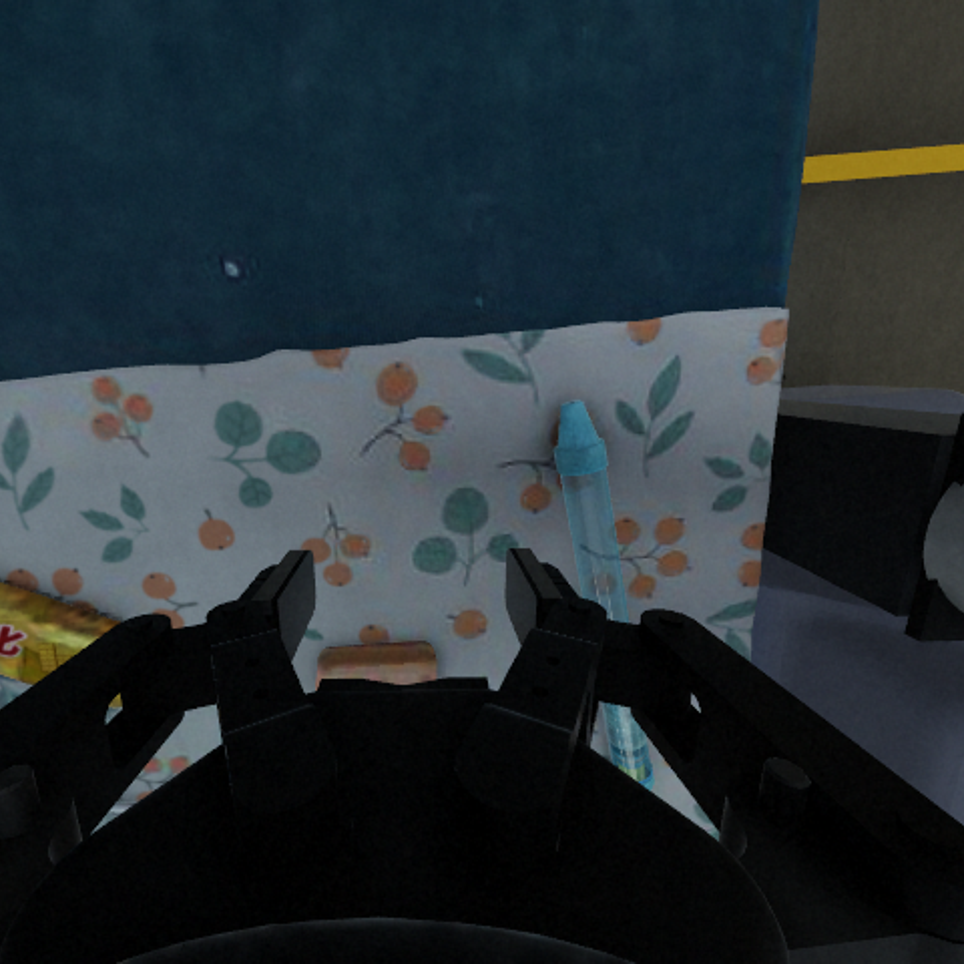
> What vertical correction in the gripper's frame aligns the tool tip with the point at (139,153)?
up 19.2 cm
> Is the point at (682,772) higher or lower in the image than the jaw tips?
lower
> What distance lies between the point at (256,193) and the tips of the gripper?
25.8 cm
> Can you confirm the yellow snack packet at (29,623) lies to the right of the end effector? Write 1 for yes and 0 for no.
0
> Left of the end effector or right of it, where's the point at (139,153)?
left
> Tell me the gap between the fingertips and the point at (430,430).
17.3 cm
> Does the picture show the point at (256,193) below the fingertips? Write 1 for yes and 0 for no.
0
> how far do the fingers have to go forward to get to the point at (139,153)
16.7 cm
